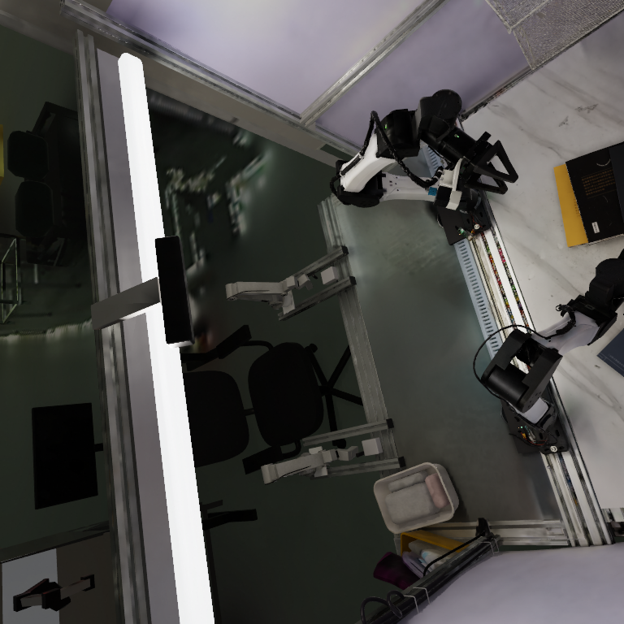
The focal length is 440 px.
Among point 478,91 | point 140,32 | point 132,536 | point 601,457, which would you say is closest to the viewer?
point 132,536

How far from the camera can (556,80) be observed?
3.782 ft

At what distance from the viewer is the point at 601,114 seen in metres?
1.076

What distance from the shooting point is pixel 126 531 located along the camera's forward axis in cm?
62.1

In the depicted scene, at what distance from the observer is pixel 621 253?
0.928 m

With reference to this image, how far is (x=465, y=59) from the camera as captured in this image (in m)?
1.184

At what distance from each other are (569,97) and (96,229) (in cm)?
115.8

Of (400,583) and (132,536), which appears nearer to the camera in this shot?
(132,536)

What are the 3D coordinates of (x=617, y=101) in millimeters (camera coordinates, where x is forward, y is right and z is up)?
(1055, 724, 498)

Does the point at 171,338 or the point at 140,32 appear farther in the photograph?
the point at 140,32

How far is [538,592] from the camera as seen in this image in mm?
830

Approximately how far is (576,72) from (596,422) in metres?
0.867

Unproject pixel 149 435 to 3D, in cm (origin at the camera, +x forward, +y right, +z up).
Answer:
(67.1, -24.6, -18.6)

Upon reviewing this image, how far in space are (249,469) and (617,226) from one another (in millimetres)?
1707

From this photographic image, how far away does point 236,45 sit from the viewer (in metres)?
0.999

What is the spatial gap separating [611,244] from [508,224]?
0.830ft

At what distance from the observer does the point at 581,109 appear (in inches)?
43.62
